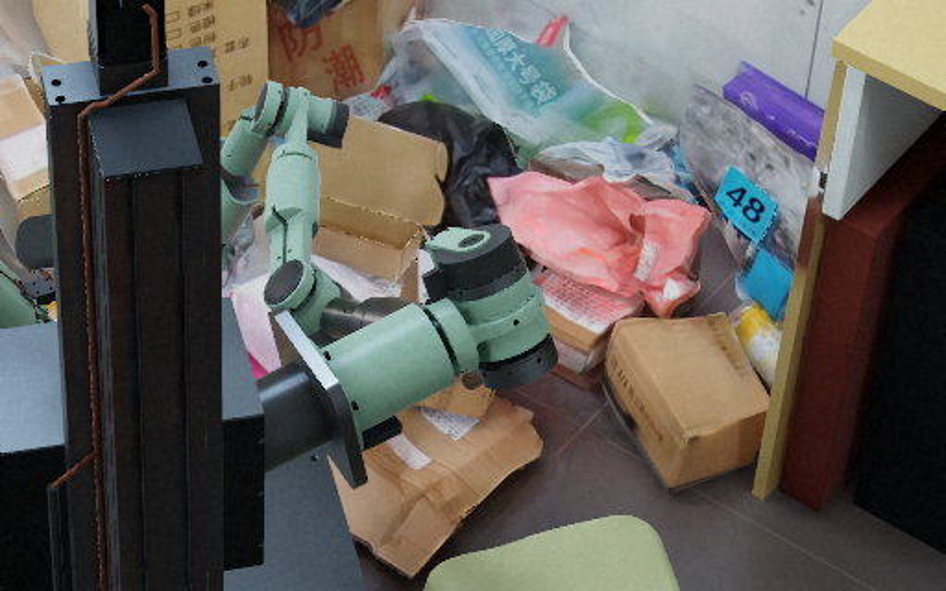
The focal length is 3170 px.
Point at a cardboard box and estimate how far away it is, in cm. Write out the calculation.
Location: (688, 403)
Opposite edges: (645, 317), (727, 472)
Apparent size = √((727 − 645)² + (472 − 317)²) = 175 px
True size ≈ 22.4 cm
Distance = focal length × true size / apparent size = 3170 × 22.4 / 175 = 405.8 cm
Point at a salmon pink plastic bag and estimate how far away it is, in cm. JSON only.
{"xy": [603, 241], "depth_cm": 410.8}
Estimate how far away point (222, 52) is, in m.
4.092
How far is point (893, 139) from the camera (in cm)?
366.7
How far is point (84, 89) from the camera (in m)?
2.554
